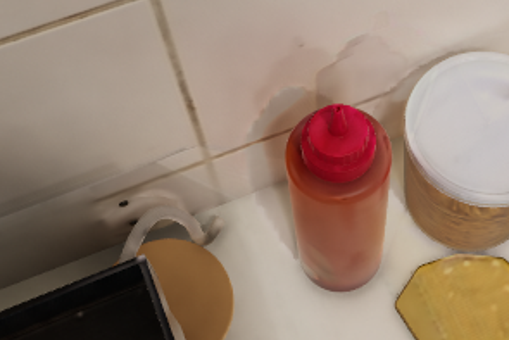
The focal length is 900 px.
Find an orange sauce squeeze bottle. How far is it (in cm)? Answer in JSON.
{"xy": [328, 251], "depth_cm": 74.9}
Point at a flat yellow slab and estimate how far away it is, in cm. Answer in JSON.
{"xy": [451, 304], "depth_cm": 84.5}
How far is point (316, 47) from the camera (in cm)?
70.7
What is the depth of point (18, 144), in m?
0.653
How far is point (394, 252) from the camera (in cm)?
87.5
